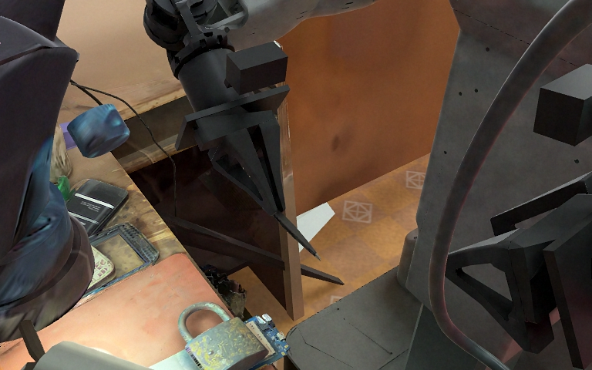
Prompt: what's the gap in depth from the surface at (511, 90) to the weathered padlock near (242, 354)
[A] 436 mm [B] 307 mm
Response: B

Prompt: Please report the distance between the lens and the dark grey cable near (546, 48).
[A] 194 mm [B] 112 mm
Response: B

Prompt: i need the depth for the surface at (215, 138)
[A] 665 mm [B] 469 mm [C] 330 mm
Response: B

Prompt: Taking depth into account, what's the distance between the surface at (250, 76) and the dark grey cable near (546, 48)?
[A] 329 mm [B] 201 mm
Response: A

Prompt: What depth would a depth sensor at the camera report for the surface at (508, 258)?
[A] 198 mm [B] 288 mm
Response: B

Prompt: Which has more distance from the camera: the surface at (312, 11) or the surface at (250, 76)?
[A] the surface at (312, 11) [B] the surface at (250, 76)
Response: A

